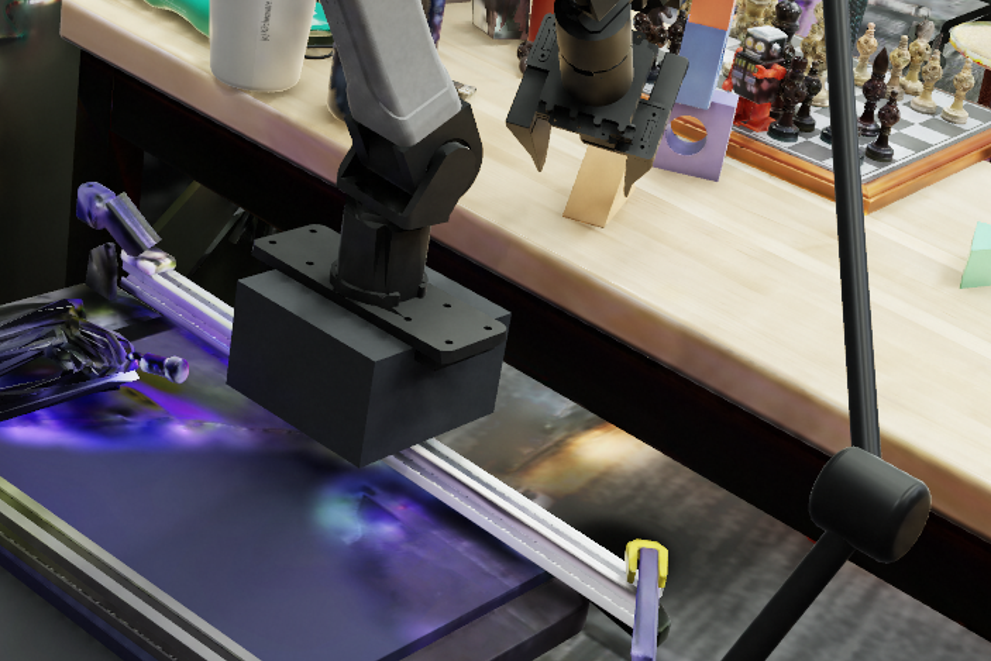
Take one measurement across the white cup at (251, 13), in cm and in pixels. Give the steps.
Actual size ≈ 8.9 cm
Edges: (210, 13), (314, 13)
Apparent size = 314 - 210 = 104 px
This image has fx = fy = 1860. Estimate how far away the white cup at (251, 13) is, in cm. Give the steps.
Distance = focal length · actual size / apparent size = 1860 · 8.9 / 104 = 159.2 cm
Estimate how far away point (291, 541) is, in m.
1.270
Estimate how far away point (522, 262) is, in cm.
150.0
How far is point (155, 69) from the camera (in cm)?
172.0
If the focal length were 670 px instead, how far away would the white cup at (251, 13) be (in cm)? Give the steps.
Distance = focal length · actual size / apparent size = 670 · 8.9 / 104 = 57.3 cm
